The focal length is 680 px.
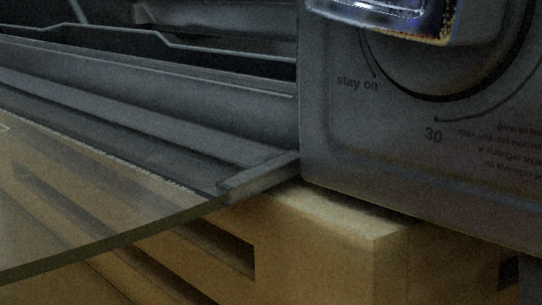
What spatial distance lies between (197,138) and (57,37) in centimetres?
16.4

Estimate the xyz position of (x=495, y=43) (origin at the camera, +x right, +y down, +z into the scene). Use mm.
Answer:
(36, -18, 111)

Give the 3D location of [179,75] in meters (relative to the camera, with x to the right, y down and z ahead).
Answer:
(-0.028, -0.024, 0.208)

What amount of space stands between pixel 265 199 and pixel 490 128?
0.064 meters

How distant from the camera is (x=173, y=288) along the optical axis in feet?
0.743

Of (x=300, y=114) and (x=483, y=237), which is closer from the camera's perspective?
(x=483, y=237)

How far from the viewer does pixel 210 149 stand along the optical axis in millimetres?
180

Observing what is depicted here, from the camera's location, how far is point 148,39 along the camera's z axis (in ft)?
0.870

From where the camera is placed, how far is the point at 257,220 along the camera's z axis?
0.555ft

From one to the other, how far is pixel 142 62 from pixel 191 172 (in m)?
0.077

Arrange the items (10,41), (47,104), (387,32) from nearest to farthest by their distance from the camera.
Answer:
(387,32) → (47,104) → (10,41)

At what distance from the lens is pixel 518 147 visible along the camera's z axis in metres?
0.113

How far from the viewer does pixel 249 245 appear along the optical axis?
0.297 meters

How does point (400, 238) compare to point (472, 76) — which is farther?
point (400, 238)

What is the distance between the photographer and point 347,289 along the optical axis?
0.477 feet

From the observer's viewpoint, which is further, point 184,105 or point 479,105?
point 184,105

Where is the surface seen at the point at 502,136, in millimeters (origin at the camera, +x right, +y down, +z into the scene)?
(39, -3, 115)

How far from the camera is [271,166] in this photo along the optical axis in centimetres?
16.0

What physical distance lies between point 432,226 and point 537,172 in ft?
0.124

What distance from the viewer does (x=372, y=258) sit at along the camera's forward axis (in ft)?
0.449

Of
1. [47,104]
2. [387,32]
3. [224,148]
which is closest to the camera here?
[387,32]

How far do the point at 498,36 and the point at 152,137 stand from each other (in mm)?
116
